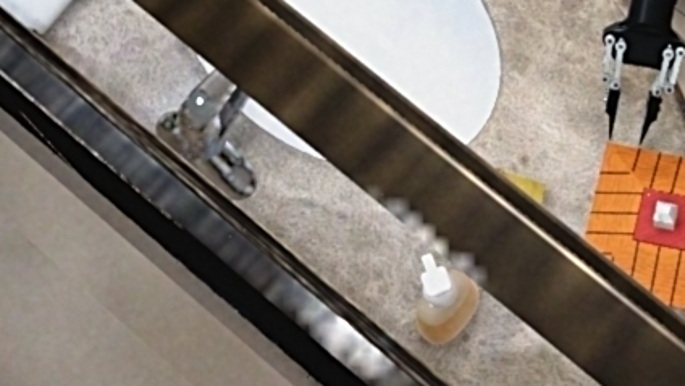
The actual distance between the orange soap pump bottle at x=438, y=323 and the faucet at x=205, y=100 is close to 0.38 metres.
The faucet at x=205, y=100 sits 2.18 metres from the camera.
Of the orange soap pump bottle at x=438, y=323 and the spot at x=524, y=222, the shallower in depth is the spot at x=524, y=222.
